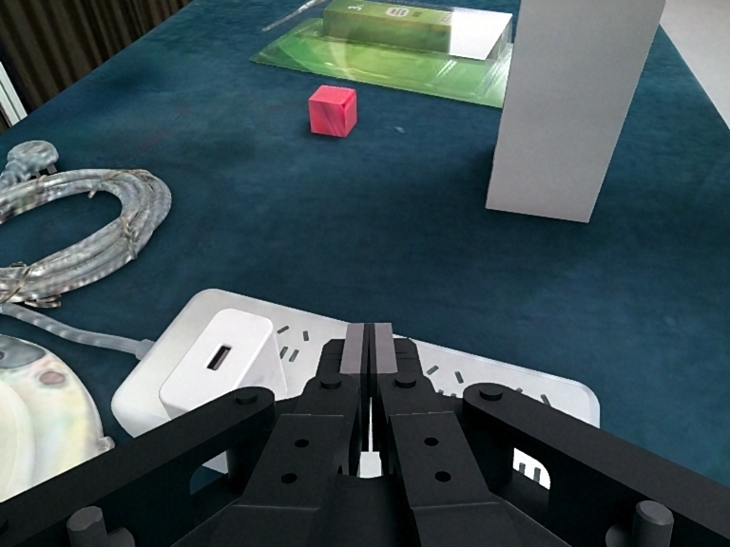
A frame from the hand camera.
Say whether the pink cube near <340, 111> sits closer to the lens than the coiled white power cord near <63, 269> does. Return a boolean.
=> False
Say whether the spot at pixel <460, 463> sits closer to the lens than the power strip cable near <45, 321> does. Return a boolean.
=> True
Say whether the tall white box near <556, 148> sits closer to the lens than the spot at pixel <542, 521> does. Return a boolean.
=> False
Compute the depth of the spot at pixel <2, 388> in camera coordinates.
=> 0.247 m
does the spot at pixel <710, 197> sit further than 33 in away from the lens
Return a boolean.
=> False
